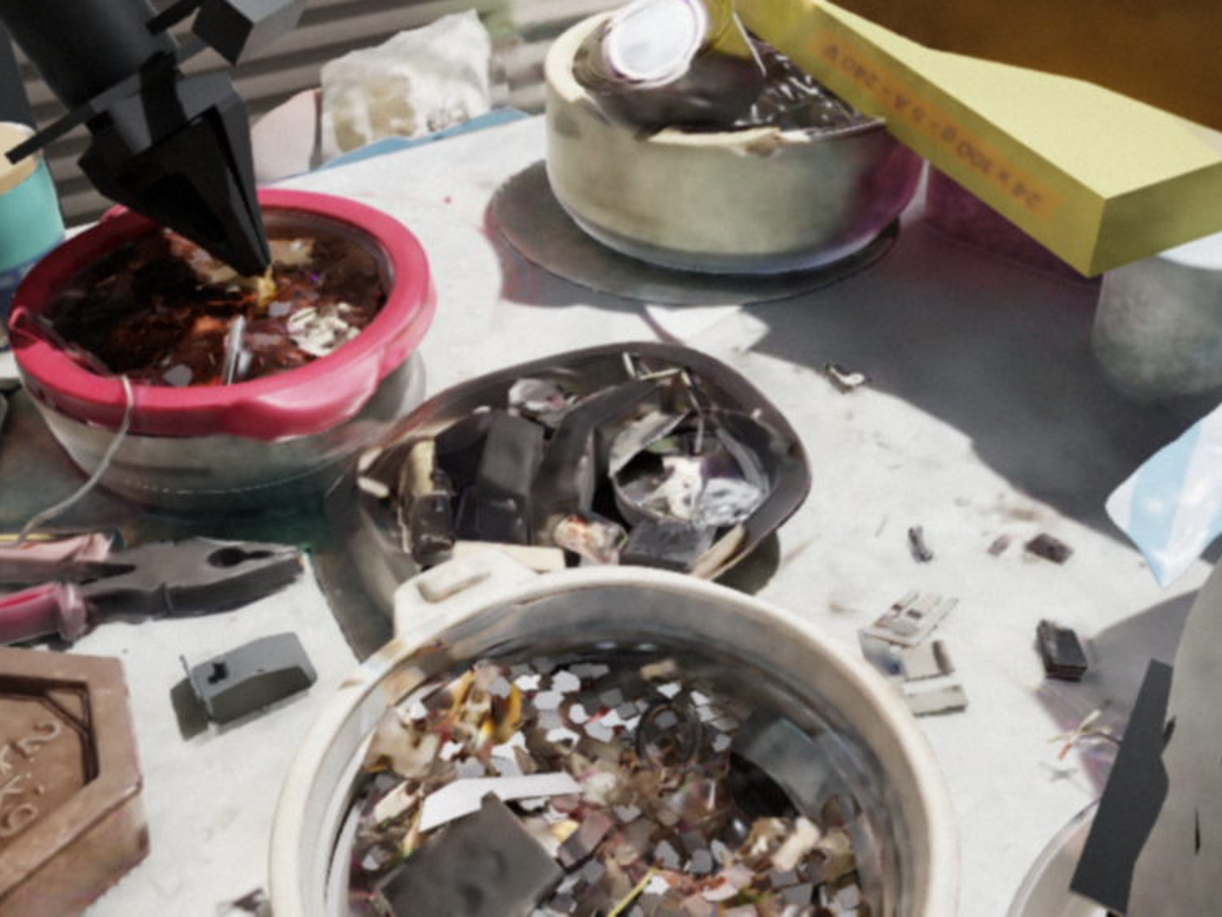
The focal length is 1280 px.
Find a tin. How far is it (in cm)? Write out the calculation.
Position in the image: (621, 70)
Opposite edges: (596, 104), (745, 33)
Apparent span = √((745 - 596)² + (104 - 33)²) = 165 px
Real span ≈ 8.8 cm
Depth = focal length · real span / apparent span = 1280 · 8.8 / 165 = 68.3 cm
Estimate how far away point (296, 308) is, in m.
0.62
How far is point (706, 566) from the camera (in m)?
0.50
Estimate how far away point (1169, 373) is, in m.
0.62
